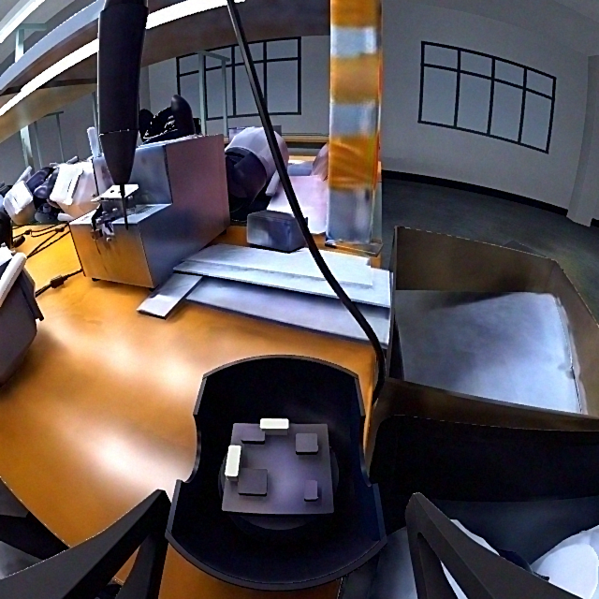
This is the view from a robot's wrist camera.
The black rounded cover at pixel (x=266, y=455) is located 0.027 m from the end effector's fingertips.
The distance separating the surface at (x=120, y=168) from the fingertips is 0.264 m.
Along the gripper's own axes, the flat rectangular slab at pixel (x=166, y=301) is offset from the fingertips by 0.120 m to the left, 0.018 m up and 0.187 m forward.
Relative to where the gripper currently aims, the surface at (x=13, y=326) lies 0.235 m to the left and 0.027 m up.
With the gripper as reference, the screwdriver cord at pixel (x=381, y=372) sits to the right.
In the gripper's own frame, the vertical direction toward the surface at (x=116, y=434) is down.
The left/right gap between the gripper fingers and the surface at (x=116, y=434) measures 0.110 m to the left.
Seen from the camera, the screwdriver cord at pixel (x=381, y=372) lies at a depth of 0.199 m.
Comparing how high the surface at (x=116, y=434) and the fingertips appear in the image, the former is higher.
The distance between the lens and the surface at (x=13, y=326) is 0.171 m.
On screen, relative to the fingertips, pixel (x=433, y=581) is lower.
